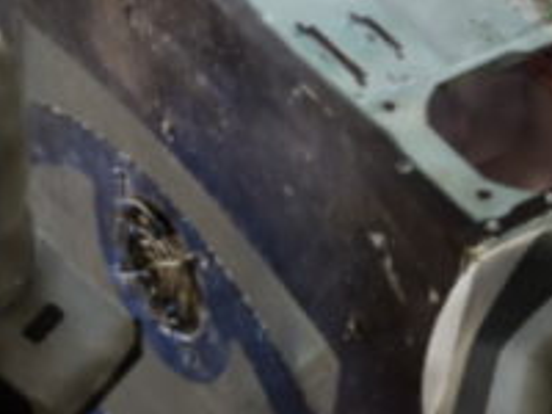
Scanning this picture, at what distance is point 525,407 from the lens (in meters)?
0.81

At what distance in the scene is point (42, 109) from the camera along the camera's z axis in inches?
53.33

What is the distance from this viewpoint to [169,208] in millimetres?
1266

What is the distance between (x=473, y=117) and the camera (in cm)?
125.2

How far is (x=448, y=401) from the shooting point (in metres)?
0.81

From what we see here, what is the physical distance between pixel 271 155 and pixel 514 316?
1.033 ft

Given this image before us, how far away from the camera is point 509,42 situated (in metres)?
1.17

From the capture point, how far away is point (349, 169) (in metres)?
1.10

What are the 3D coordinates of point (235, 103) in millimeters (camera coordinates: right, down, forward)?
(-19, -48, 1166)

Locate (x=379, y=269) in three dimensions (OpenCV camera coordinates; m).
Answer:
(0.045, 0.027, 1.110)

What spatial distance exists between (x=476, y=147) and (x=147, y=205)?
6.73 inches

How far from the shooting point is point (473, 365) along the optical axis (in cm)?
82.6

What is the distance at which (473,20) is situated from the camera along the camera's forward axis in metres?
1.18

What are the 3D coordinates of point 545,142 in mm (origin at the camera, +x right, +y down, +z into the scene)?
(135, -33, 1274)
